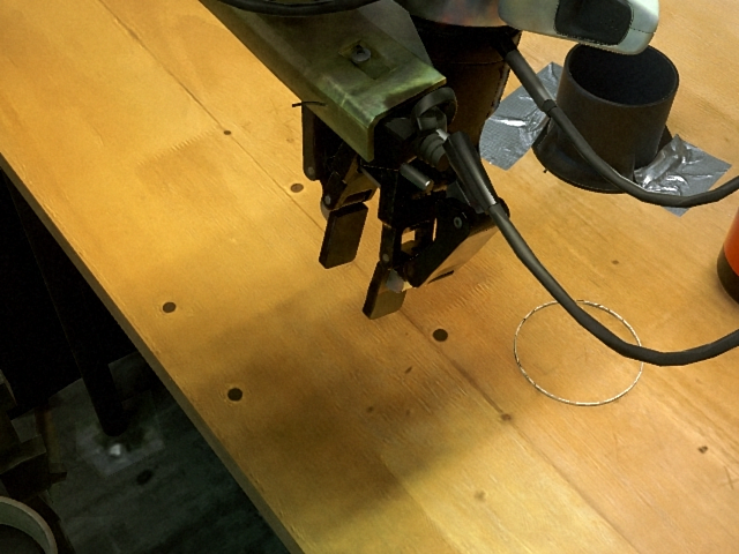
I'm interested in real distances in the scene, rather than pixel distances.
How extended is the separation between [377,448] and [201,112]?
31.5cm

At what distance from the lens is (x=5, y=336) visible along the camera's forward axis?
1445 mm

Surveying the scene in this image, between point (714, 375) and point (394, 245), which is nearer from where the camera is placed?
point (394, 245)

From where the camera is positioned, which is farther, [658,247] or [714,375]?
[658,247]

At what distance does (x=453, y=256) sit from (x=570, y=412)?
175 mm

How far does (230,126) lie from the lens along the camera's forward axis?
2.458 feet

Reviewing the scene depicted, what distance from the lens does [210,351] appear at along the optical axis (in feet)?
2.032

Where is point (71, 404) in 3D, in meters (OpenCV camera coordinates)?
(-0.474, 0.203, 1.598)

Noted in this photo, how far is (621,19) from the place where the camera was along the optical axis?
402 mm

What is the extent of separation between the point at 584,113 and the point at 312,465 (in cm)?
30.4

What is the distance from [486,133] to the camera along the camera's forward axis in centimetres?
74.7

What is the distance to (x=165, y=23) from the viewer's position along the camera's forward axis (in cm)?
82.7

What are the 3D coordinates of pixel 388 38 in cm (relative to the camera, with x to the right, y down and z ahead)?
(0.7, -8.8, 36.9)

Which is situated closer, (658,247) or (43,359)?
(658,247)

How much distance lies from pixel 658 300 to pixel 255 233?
269 mm

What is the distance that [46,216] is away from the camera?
2.283 ft

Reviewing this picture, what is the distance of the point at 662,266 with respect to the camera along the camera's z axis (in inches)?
26.27
